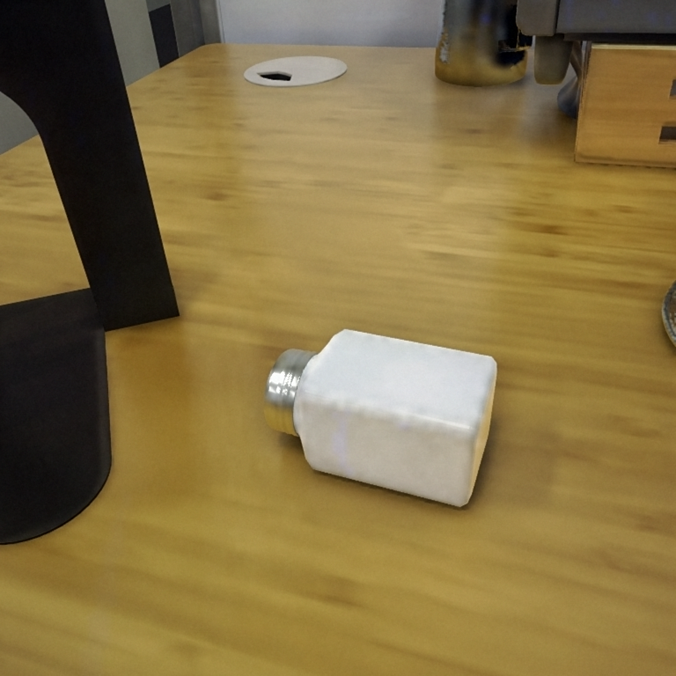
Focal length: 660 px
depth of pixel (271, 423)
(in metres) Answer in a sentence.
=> Its depth is about 0.216 meters.
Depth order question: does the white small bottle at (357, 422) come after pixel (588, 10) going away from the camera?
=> No.
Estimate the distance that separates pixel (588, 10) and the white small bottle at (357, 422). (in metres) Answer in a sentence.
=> That's roughly 0.287 meters.
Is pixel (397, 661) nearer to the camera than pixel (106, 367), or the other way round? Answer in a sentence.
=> It's pixel (397, 661).
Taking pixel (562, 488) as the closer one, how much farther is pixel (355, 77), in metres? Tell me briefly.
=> About 0.366 meters.
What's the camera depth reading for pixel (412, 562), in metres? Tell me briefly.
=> 0.188 meters, roughly.
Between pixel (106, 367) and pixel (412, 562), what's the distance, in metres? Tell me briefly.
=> About 0.149 meters.
